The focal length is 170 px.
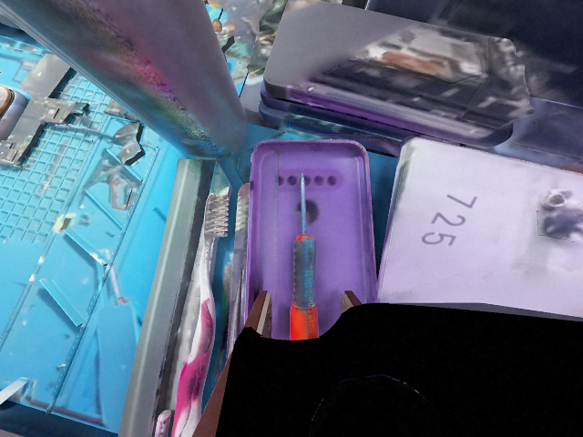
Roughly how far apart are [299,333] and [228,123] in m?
0.121

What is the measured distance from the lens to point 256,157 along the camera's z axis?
0.103 metres

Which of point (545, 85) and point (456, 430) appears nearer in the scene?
point (456, 430)

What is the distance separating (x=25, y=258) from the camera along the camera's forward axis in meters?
0.112

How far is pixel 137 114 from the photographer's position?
0.076 metres

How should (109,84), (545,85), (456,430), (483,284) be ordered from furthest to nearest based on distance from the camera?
1. (545,85)
2. (483,284)
3. (109,84)
4. (456,430)

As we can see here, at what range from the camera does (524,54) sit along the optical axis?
0.373 ft

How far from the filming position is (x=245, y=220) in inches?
4.12

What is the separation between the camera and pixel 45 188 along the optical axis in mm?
120

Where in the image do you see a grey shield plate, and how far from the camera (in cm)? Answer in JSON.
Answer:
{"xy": [42, 93], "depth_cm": 12.7}

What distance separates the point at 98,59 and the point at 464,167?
0.165 m

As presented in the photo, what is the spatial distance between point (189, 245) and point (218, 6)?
20.6cm

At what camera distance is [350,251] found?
3.93 inches

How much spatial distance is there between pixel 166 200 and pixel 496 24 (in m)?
0.241

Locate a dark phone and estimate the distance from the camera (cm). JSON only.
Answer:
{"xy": [385, 86], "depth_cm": 9.7}

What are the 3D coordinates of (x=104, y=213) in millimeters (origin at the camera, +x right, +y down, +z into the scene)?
(-130, -3, 117)

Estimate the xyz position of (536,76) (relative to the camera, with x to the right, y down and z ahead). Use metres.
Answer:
(0.179, -0.103, 0.123)

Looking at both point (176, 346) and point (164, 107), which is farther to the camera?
point (176, 346)

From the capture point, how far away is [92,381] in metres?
0.101
